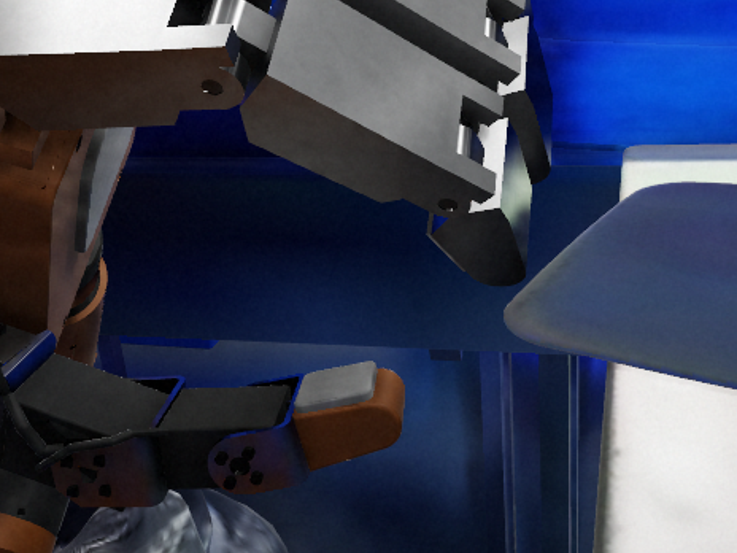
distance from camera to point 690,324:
0.228 meters.
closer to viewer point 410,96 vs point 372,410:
Point 410,96.
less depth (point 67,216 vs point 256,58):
Point 256,58.
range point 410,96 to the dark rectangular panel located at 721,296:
0.105 meters.
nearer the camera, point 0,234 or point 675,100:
Point 0,234.
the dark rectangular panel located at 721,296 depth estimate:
0.241 meters.
